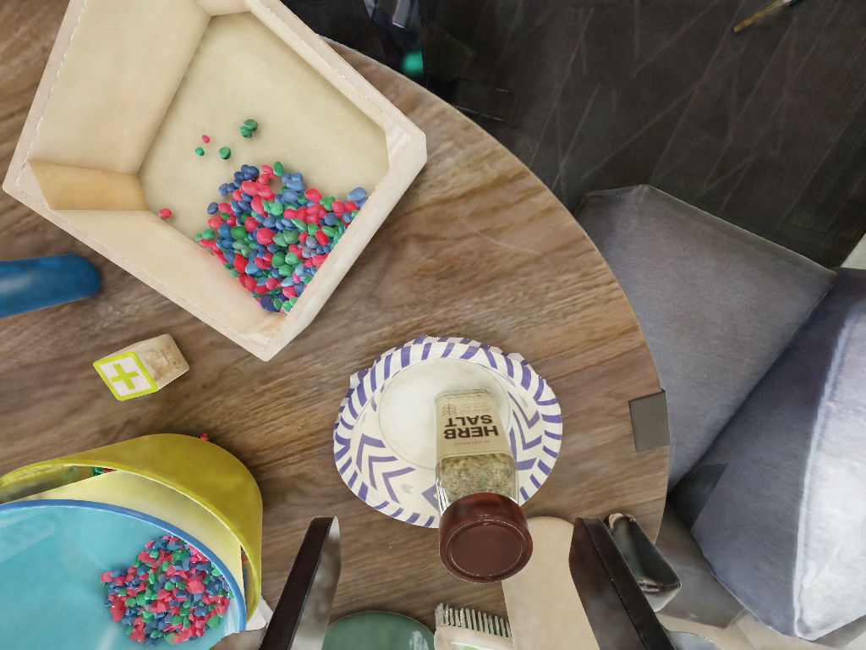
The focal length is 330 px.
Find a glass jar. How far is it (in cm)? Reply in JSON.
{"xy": [468, 425], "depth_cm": 19.8}
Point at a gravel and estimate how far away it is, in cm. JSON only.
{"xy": [180, 605], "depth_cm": 23.7}
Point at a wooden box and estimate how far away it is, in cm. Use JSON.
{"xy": [224, 73], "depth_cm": 17.4}
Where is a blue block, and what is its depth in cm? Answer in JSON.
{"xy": [30, 276], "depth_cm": 18.0}
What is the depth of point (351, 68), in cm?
12.8
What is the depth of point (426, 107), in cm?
18.6
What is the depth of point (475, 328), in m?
0.230
